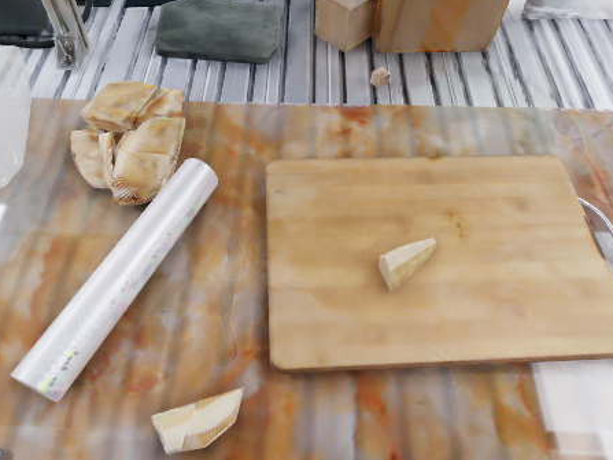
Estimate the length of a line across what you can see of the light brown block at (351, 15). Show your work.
Real size: about 8.0 cm
Edges: (316, 9), (374, 19)
Size in the image = sqrt((374 - 316)^2 + (19 - 9)^2) = 59 px
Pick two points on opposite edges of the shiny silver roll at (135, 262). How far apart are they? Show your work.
Real size: about 25.6 cm
Edges: (32, 389), (212, 170)
Size in the image = sqrt((212 - 32)^2 + (389 - 170)^2) = 283 px
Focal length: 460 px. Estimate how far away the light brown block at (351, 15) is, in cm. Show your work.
Distance = focal length * real size / size in the image = 460 * 8.0 / 59 = 62.4 cm
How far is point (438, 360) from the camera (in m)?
0.39
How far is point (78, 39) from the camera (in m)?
0.59
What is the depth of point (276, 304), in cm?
41.5
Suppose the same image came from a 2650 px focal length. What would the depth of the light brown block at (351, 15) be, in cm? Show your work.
Distance = focal length * real size / size in the image = 2650 * 8.0 / 59 = 359.3 cm
